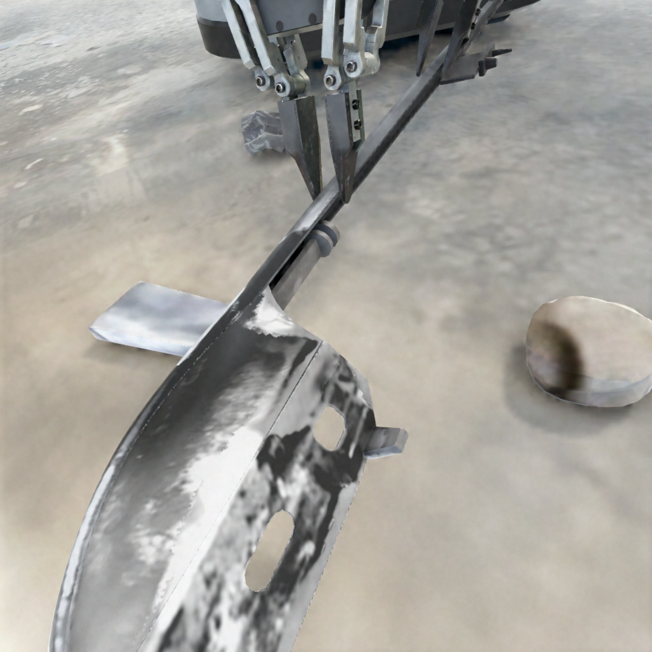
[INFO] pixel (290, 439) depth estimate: 15 cm
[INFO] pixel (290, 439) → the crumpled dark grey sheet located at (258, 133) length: 50 cm
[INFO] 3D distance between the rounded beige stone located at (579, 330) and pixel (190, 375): 21 cm
